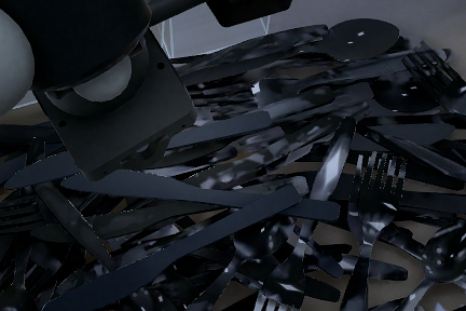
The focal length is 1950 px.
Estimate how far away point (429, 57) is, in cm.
127.0
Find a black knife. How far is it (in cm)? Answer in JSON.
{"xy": [93, 300], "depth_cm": 115.2}
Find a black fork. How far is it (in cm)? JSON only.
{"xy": [455, 104], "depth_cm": 125.3}
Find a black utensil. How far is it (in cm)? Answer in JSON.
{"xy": [315, 292], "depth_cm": 117.7}
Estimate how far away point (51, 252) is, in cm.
119.4
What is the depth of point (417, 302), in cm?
118.3
